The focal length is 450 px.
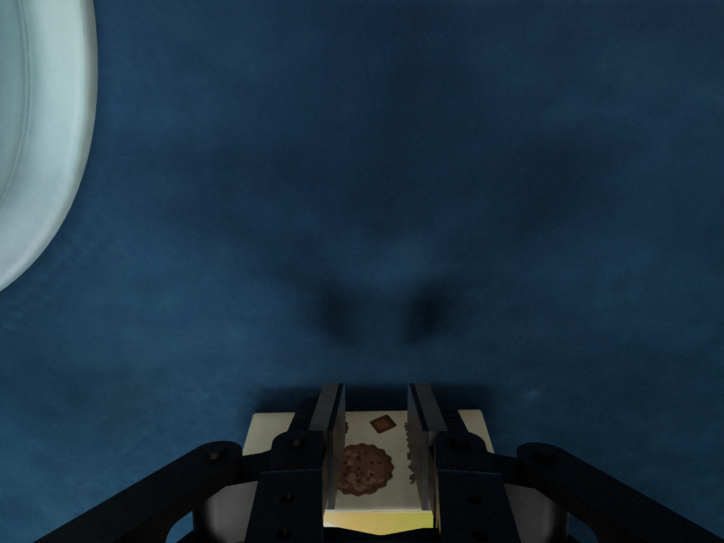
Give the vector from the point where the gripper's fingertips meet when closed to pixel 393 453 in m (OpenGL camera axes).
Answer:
(0.008, -0.023, -0.029)

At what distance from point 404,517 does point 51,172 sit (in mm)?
165

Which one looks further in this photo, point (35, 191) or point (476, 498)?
point (35, 191)

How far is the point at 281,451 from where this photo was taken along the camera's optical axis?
10.5 centimetres

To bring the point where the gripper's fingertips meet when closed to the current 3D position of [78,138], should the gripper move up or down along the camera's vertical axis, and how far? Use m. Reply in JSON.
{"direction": "up", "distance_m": 0.090}

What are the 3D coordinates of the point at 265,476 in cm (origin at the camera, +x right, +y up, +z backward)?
(-1.8, -3.9, -8.7)

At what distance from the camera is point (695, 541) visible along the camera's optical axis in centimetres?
7.6

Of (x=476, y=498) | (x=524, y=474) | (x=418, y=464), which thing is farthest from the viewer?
(x=418, y=464)

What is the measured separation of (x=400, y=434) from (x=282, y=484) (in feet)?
0.360

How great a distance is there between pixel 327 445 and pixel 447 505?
0.154 ft

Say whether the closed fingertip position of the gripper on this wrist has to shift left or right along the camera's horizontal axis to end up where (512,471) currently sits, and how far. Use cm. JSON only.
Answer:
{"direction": "right", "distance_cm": 3.0}

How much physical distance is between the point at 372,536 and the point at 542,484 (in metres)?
0.040

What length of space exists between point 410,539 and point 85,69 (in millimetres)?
149

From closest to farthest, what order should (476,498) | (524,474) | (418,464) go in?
(476,498) < (524,474) < (418,464)

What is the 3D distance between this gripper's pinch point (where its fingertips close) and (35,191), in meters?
0.134

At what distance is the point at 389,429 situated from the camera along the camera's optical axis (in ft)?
0.618

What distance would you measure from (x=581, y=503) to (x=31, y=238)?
0.595 ft

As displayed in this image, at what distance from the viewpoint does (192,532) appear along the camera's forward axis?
0.350 feet

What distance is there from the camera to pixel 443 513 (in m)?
0.076

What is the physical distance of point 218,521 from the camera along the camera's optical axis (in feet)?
0.331

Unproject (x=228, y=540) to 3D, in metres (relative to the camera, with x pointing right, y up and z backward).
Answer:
(-0.030, -0.061, -0.102)

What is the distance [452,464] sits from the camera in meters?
0.099

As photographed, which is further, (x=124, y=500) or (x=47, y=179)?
(x=47, y=179)

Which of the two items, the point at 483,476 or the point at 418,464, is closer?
the point at 483,476

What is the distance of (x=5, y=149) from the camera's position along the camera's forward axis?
13.6cm

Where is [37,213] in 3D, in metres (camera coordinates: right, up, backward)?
(-0.109, 0.019, -0.153)

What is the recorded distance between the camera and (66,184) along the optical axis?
149 mm
